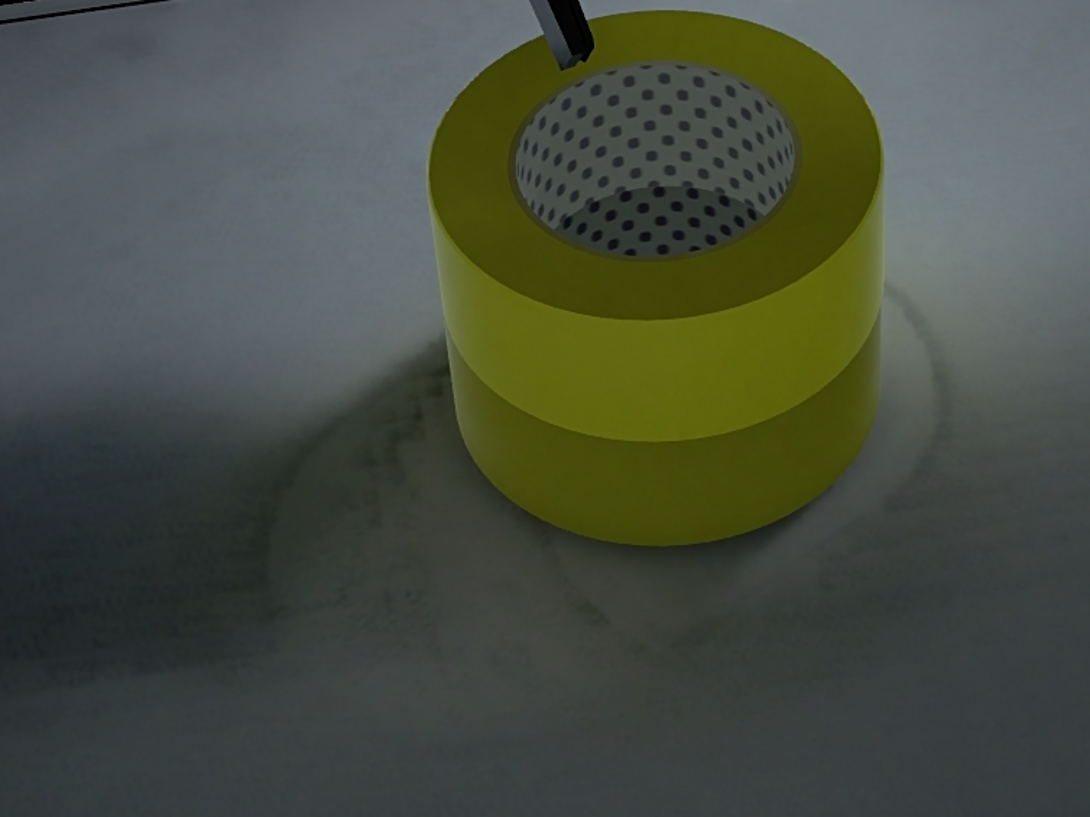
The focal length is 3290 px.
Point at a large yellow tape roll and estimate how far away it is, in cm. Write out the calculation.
Pixel: (677, 337)
Edge pixels: (432, 226), (884, 226)
Size in the image = 884 - 432 = 452 px
Actual size ≈ 12.1 cm
Distance = focal length · actual size / size in the image = 3290 · 12.1 / 452 = 88.1 cm
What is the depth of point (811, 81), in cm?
91.6
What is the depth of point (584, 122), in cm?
92.9
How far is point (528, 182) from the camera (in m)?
0.92
